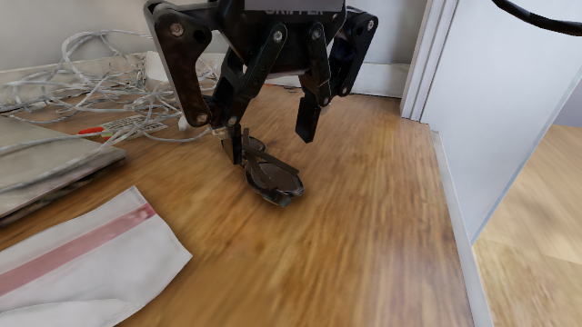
The depth of the spot at pixel 391,168 is 228 millimeters.
The camera is separated from the spot at pixel 402,206 by 182 millimeters.
Looking through the camera, the tangled white cables @ 35,106 is about 363 millimeters away.
The spot at pixel 358,115 lies at roughly 349 millimeters from the camera.
In camera coordinates, the sunglasses @ 264,176 has a depth of 188 millimeters.
Between the grey laptop @ 56,188 and the spot at pixel 495,170, the object deeper in the scene is the spot at pixel 495,170.
The spot at pixel 557,278 appears at a camera distance of 905 millimeters.
